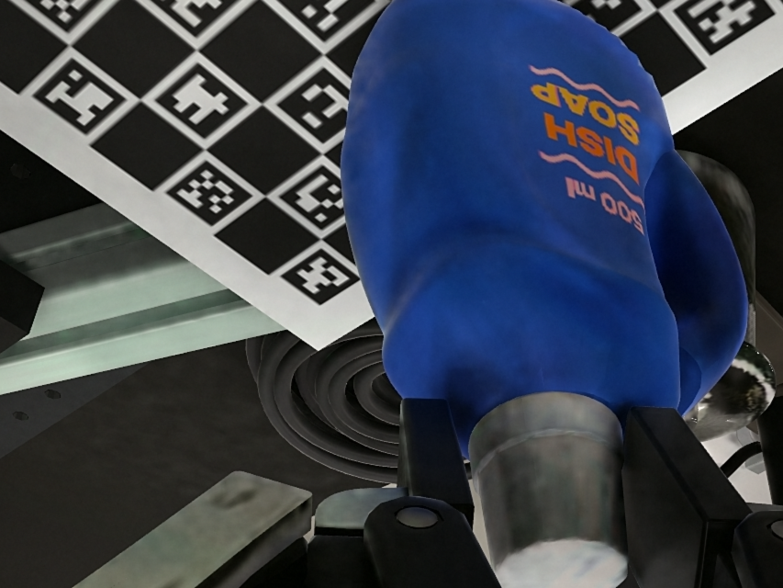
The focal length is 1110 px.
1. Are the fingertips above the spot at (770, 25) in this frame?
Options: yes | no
no
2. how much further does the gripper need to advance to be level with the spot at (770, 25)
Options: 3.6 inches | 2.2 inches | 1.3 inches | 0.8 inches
3.6 inches
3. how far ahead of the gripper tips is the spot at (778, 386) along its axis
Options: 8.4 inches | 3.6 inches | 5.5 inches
8.4 inches
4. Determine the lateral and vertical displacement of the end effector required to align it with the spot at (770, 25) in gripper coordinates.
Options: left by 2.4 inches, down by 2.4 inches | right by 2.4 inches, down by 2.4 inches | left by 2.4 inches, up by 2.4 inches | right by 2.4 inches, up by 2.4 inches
right by 2.4 inches, up by 2.4 inches
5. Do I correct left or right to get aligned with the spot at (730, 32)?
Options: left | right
right
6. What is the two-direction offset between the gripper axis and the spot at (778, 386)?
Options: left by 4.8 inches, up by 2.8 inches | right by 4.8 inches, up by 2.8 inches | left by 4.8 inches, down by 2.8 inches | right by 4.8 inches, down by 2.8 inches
right by 4.8 inches, down by 2.8 inches
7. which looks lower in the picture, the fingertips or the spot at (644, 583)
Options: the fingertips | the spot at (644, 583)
the spot at (644, 583)
